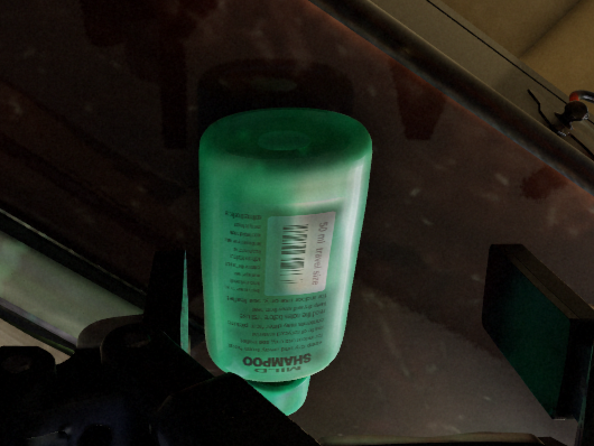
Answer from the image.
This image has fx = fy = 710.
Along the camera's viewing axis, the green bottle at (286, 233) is 16.5cm out.
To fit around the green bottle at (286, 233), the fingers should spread 3.9cm.
